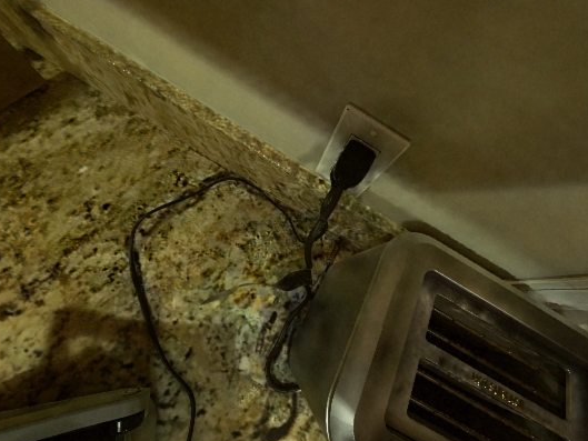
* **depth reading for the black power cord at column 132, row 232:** 12.5 inches
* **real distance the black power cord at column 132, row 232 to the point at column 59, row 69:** 13.3 inches
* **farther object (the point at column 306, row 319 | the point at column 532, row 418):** the point at column 306, row 319
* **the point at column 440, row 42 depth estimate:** 5.0 inches
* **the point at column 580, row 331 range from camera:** 7.2 inches
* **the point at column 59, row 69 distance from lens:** 16.1 inches
